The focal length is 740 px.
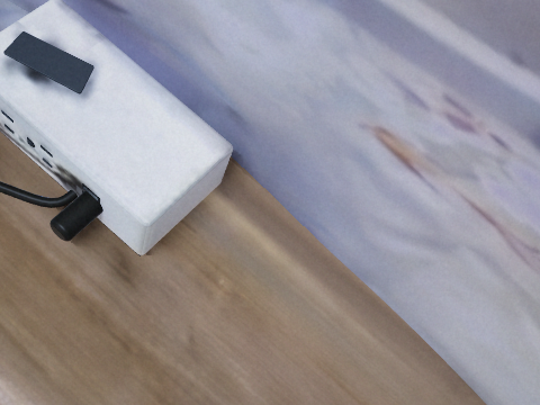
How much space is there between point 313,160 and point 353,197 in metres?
0.030

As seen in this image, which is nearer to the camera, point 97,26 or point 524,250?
point 524,250

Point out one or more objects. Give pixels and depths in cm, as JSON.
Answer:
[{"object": "white power outlet box", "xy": [165, 161], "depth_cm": 39.9}]

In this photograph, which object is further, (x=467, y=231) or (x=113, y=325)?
(x=113, y=325)

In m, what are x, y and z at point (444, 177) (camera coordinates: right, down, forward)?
(0.078, -0.011, 0.329)

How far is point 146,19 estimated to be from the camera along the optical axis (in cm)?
42.0

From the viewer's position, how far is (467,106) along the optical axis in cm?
28.3

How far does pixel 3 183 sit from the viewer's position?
418 mm

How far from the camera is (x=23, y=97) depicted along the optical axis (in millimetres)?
396

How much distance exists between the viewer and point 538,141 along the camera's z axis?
267mm

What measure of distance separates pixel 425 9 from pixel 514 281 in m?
0.141

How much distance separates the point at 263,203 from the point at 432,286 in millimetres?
117

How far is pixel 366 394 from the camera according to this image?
41.7 centimetres

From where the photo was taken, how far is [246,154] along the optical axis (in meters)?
0.450

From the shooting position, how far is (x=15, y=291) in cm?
39.9

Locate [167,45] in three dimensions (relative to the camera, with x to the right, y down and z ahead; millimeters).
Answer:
(-60, -91, 429)

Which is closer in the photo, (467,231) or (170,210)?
(467,231)

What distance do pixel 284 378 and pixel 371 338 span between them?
0.193ft
